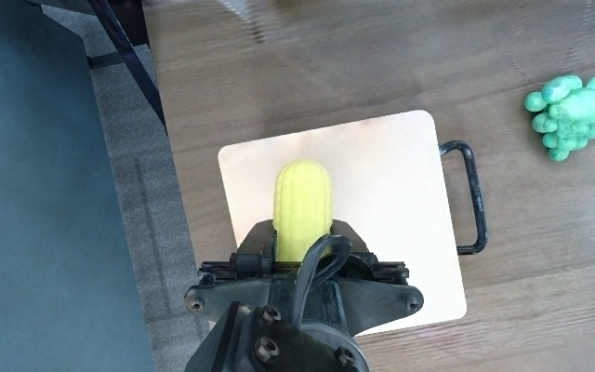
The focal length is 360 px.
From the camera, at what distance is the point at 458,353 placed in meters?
0.364

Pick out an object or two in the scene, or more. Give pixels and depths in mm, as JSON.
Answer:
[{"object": "green toy grapes", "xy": [575, 102], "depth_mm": 315}]

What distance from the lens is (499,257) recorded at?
1.182 feet

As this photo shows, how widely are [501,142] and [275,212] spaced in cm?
27.1

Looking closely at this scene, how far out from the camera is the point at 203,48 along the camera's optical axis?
36.1 centimetres

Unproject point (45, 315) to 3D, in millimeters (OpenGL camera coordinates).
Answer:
(-487, -250, -701)

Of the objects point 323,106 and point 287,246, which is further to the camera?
point 323,106

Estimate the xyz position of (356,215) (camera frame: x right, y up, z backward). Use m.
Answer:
(0.042, -0.021, -0.257)

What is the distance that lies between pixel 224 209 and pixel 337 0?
0.770ft

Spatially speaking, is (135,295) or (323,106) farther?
(135,295)

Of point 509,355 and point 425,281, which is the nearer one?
point 425,281

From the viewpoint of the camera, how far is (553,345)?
0.361 meters

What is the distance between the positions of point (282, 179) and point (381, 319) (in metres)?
0.085

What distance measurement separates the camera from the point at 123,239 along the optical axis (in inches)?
40.83

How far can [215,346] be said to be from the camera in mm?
87

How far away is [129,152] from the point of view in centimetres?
109.2

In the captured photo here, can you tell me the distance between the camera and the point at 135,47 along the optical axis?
3.552ft
